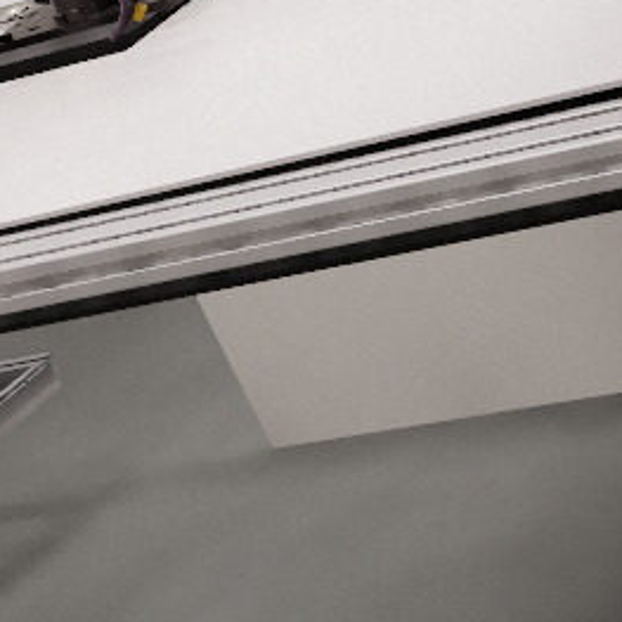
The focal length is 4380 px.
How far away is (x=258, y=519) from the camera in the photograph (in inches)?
177.82

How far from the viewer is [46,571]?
468.0 cm

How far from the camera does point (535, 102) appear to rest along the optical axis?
97.69 inches

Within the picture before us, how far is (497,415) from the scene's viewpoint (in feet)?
14.667

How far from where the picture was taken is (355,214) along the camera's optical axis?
249.9 cm

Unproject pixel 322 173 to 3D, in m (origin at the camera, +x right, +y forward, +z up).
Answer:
(0.007, 2.557, 0.080)

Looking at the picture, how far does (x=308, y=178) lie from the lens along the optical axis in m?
2.571

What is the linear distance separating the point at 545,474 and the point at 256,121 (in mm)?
1565

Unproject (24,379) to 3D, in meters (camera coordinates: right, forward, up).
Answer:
(-0.309, 4.735, -0.074)

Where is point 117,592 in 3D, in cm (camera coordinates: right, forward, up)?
(-19.9, 451.1, -28.9)

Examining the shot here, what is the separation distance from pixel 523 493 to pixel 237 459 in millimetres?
571

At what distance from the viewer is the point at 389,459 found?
14.758ft

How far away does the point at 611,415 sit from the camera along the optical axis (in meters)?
4.316

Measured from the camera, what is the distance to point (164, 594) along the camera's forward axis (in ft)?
14.560
